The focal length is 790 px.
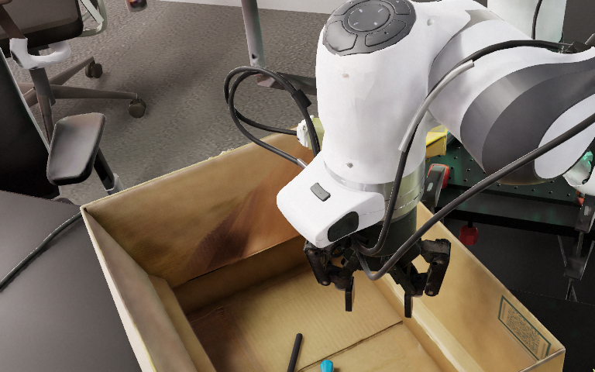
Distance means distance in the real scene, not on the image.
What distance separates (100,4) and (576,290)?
63.96 inches

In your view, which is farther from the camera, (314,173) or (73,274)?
(73,274)

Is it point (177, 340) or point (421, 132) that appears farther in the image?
point (177, 340)

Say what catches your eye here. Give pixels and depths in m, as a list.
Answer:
- pen (300, 335): 1.080 m

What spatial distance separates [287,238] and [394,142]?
52.9cm

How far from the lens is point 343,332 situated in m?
1.08

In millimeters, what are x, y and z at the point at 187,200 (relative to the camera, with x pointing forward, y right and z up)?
(1015, -141, -18)

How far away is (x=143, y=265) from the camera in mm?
1036

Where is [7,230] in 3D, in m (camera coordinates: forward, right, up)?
(1.336, -0.491, -0.075)

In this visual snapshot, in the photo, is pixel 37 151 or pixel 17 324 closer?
pixel 17 324

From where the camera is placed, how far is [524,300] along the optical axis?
3.644 ft

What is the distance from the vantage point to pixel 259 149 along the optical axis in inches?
40.41

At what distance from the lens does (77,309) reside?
1.18m

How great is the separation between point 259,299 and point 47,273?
1.165 ft

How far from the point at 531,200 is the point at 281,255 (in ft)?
1.26

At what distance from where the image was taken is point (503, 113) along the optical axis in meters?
0.56

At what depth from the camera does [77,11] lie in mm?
2481

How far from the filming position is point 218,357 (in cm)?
107.4
